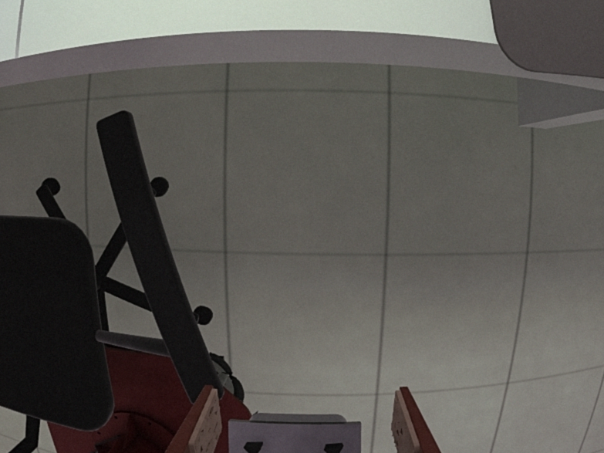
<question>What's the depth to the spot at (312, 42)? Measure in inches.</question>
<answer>roughly 8.9 in</answer>
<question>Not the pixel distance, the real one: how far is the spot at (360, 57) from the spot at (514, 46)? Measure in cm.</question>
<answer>roughly 10.4 cm</answer>
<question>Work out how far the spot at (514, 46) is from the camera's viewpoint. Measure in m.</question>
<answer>roughly 0.196 m</answer>
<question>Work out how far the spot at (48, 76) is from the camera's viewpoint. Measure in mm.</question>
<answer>roughly 269 mm</answer>
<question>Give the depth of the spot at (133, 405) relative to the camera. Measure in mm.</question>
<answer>roughly 795 mm</answer>
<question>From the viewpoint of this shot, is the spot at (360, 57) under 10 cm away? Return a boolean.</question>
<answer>false</answer>
